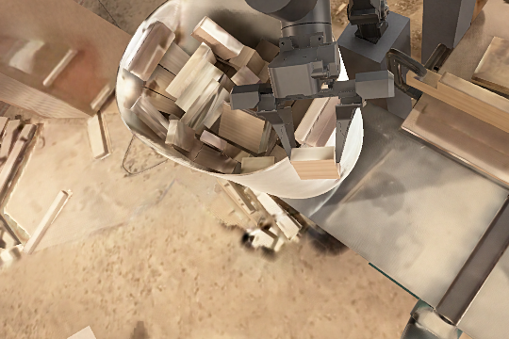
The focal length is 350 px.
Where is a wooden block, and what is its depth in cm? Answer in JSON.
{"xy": [329, 169], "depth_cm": 42.6}
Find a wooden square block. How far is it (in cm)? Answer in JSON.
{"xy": [500, 57], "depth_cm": 77.1}
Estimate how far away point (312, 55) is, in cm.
34.5
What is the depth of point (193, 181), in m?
1.98
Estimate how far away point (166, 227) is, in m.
1.96
